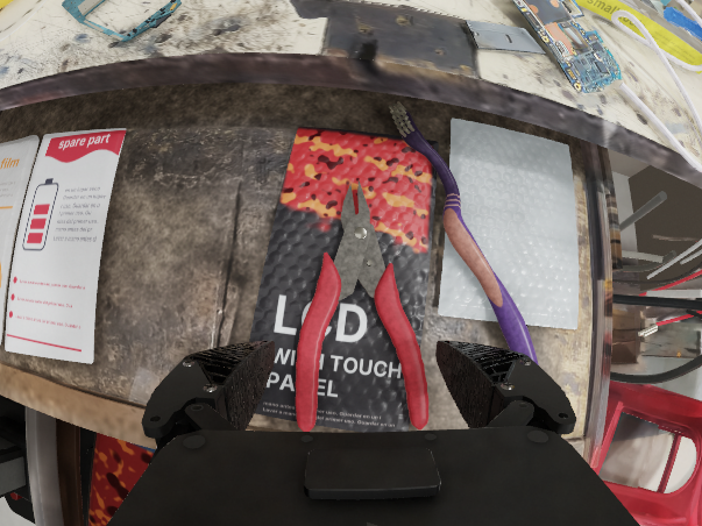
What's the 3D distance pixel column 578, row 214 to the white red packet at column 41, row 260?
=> approximately 379 mm
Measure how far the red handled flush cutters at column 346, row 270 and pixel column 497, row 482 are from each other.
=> approximately 155 mm
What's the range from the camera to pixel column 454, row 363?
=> approximately 152 mm
